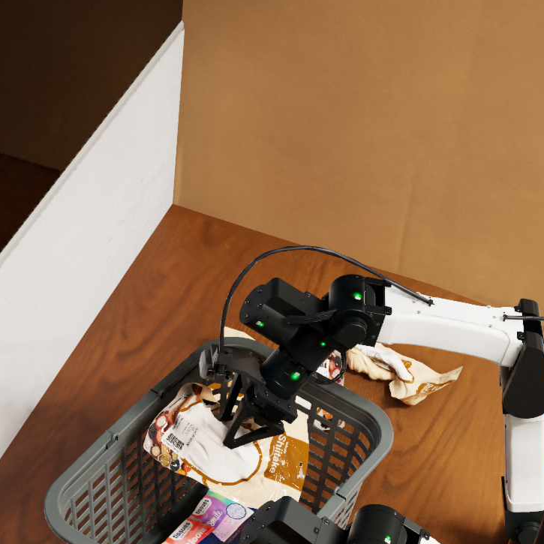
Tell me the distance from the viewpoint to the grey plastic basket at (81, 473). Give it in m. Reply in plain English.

That's 2.12 m.

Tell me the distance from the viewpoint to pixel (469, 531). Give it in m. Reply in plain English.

That's 2.46 m.

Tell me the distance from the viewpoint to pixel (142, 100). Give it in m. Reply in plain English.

That's 2.62 m.

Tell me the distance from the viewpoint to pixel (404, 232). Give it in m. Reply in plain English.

That's 2.82 m.

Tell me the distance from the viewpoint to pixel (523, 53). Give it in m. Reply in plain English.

That's 2.52 m.

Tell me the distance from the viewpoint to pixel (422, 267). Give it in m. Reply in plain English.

That's 2.85 m.

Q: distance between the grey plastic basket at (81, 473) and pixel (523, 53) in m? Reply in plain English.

It's about 0.94 m.

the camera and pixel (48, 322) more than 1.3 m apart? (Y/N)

Y

